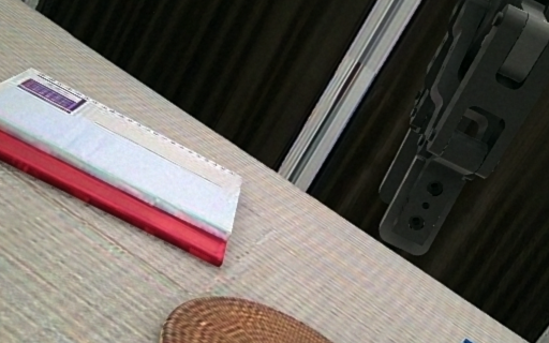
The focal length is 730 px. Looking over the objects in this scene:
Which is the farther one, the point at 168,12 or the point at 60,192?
the point at 168,12

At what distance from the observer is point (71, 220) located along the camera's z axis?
0.481 m

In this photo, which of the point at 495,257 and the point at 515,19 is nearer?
the point at 515,19

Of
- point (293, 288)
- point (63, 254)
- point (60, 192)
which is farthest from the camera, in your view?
point (293, 288)

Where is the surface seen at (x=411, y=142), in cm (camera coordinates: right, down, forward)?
(6.6, -1.4, 35.0)

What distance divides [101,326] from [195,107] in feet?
2.744

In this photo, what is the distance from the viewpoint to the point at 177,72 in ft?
3.938

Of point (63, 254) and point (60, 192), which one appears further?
point (60, 192)

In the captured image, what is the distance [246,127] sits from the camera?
120.7 centimetres

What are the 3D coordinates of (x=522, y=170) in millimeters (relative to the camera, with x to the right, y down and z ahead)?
(411, -1, 1201)

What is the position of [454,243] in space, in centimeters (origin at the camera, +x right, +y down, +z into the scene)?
(30.9, 12.5, 125.0)

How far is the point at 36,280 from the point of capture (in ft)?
1.335

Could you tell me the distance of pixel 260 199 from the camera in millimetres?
682

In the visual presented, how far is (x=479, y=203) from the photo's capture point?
1.221 meters

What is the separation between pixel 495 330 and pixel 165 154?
0.353m

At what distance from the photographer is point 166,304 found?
0.449 m

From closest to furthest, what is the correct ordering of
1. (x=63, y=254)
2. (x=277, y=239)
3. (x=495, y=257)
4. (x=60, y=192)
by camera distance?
(x=63, y=254) → (x=60, y=192) → (x=277, y=239) → (x=495, y=257)

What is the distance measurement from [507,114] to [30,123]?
1.291 ft

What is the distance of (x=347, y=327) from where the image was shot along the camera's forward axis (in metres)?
0.544

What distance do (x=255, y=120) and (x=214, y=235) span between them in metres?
0.663

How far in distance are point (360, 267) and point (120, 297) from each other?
0.285 meters

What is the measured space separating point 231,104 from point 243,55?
8.4 cm

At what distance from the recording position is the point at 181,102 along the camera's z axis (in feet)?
3.981
